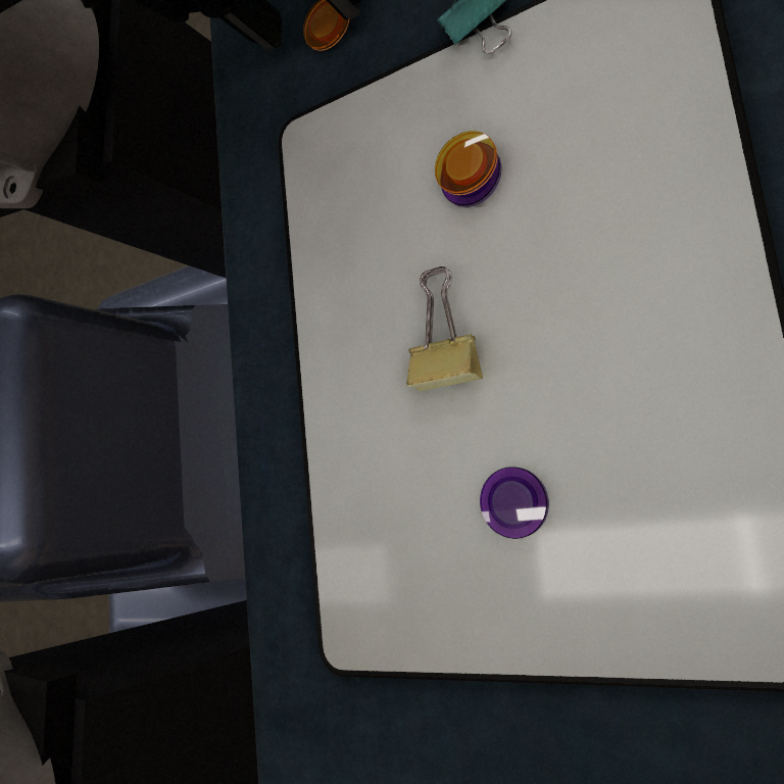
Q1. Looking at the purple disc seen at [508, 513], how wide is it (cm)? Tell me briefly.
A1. I'd say 3.0 centimetres.

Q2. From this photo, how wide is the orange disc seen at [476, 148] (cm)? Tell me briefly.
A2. That'd be about 3.0 centimetres.

